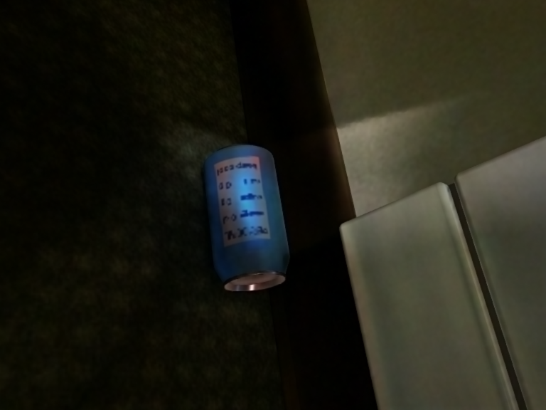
Prompt: depth of the spot at (226, 360)
Use centimetres. Digits only.
Response: 43.2

Prompt: depth of the spot at (225, 50)
Use centimetres. Digits only.
Response: 60.2

Prompt: depth of the spot at (309, 20)
Use centimetres. Digits only.
Response: 55.4

Prompt: depth of the spot at (513, 300)
Use centimetres. Digits only.
Response: 24.3

Prompt: depth of the spot at (523, 25)
Use centimetres. Digits only.
Response: 40.2

Prompt: depth of the spot at (38, 354)
Use centimetres. Digits only.
Response: 31.9

Prompt: how far between the spot at (301, 173) and the spot at (226, 360)
Use centimetres. Digits only.
Response: 19.3

